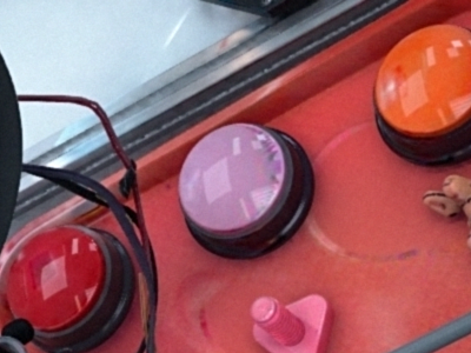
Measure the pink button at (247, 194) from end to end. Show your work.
Actual size ≈ 8.4 cm
Endpoints: (247, 123), (247, 260)
Apparent size = 260 − 123 = 137 px
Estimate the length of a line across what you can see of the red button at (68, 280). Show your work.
Actual size ≈ 8.3 cm
Endpoints: (36, 235), (109, 338)
Apparent size = √((109 − 36)² + (338 − 235)²) = 126 px
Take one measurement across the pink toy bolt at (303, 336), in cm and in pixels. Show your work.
Actual size ≈ 4.5 cm
Endpoints: (255, 339), (330, 335)
Apparent size = √((330 − 255)² + (339 − 335)²) = 75 px
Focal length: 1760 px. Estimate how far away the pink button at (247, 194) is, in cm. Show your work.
Depth = focal length × actual size / apparent size = 1760 × 8.4 / 137 = 107.9 cm
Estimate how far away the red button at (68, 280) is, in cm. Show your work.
Depth = focal length × actual size / apparent size = 1760 × 8.3 / 126 = 115.9 cm
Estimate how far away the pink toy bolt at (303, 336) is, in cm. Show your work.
Depth = focal length × actual size / apparent size = 1760 × 4.5 / 75 = 105.6 cm
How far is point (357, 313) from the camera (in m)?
1.049
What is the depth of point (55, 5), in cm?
123.2
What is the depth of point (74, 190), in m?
0.937
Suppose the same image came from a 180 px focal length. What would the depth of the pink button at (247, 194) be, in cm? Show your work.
Depth = focal length × actual size / apparent size = 180 × 8.4 / 137 = 11.0 cm
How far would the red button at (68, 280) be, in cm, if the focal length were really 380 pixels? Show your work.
Depth = focal length × actual size / apparent size = 380 × 8.3 / 126 = 25.0 cm
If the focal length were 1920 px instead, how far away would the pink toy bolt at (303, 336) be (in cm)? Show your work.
Depth = focal length × actual size / apparent size = 1920 × 4.5 / 75 = 115.2 cm
